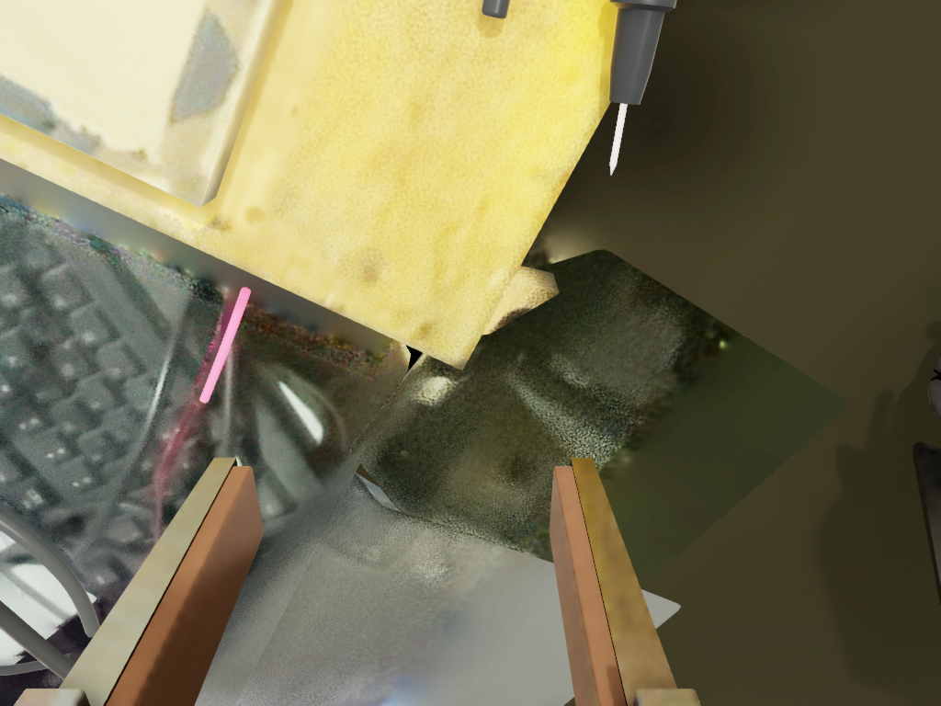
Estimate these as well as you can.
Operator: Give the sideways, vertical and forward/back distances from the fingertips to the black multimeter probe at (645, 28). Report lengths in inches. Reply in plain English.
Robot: About 2 inches to the right, 3 inches up and 3 inches forward.
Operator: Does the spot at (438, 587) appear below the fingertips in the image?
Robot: Yes.
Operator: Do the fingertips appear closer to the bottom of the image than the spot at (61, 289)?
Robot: Yes.
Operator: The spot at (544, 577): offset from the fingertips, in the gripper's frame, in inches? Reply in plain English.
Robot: In gripper coordinates, the offset from the fingertips to the spot at (544, 577) is 2 inches to the right, 10 inches down and 9 inches forward.
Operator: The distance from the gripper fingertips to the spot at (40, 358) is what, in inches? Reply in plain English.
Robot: About 10 inches from the spot at (40, 358).
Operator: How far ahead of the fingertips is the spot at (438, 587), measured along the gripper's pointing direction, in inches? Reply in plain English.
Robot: Something like 9 inches.
